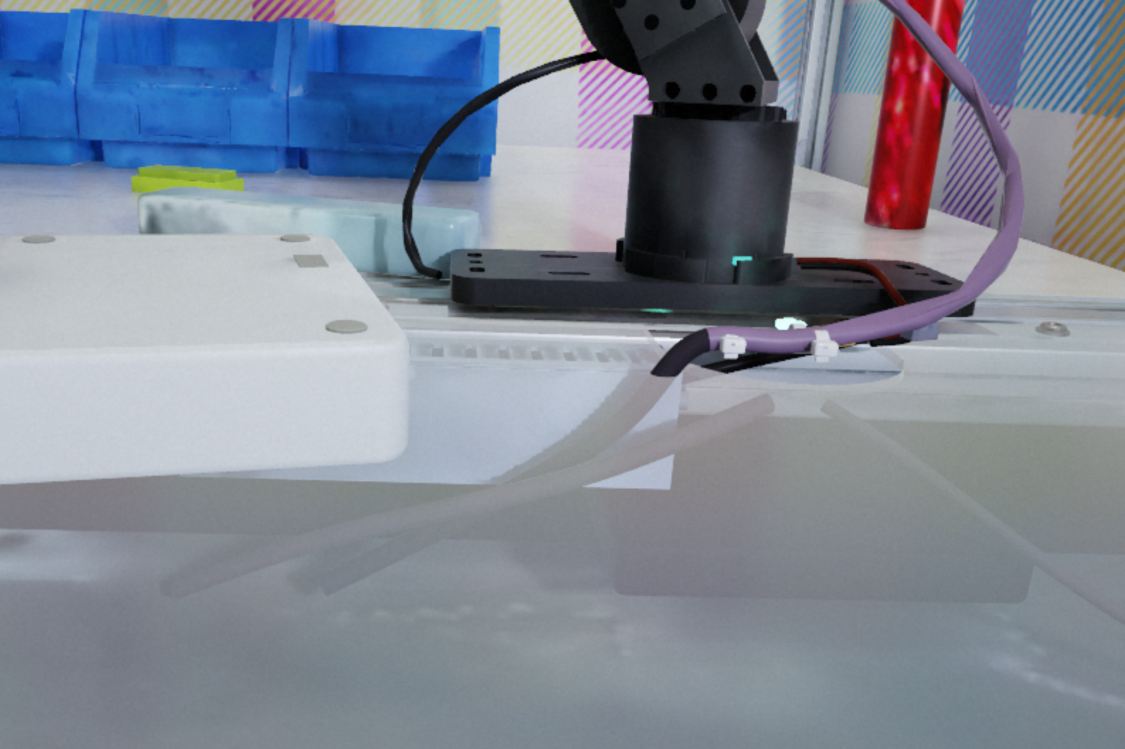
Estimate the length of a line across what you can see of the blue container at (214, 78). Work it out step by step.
Actual size: about 15.2 cm
Opposite edges: (76, 88), (288, 95)
Size in the image = sqrt((288 - 76)^2 + (95 - 88)^2) = 212 px
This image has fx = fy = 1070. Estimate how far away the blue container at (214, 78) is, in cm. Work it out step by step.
Distance from the camera = focal length * actual size / size in the image = 1070 * 15.2 / 212 = 76.7 cm
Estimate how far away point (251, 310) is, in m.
0.265
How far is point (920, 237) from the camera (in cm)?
63.8
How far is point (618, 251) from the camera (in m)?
0.437
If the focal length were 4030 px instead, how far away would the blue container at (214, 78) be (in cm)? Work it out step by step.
Distance from the camera = focal length * actual size / size in the image = 4030 * 15.2 / 212 = 288.9 cm
